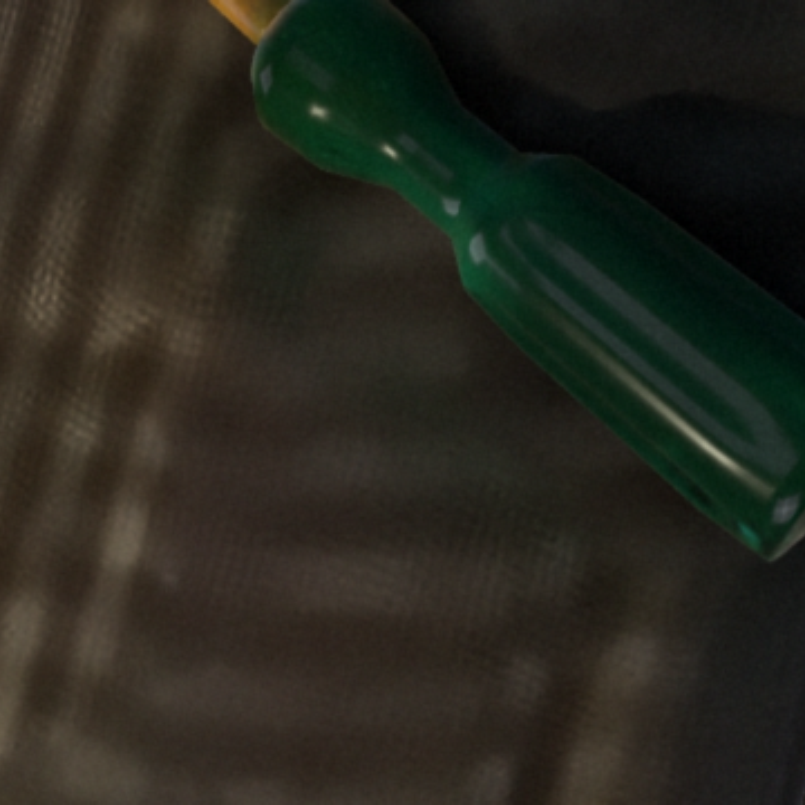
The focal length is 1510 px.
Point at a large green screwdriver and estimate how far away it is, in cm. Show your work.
Position in the image: (582, 271)
Endpoints: (487, 314), (605, 177)
Size in the image = sqrt((605 - 487)^2 + (314 - 177)^2) = 181 px
True size: about 2.0 cm
Depth = focal length * true size / size in the image = 1510 * 2.0 / 181 = 16.7 cm
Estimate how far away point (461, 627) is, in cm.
18.2
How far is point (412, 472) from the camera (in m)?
0.183
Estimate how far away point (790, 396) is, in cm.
15.3
